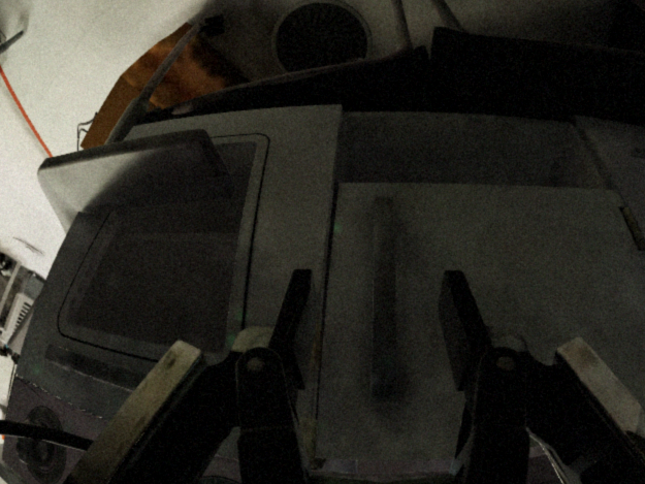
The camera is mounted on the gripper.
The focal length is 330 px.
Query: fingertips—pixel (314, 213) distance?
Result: around 11.5 centimeters
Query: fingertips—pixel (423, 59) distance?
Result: around 32.6 centimeters
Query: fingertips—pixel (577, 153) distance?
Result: around 28.8 centimeters
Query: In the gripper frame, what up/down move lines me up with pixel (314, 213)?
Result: down: 2.4 centimeters
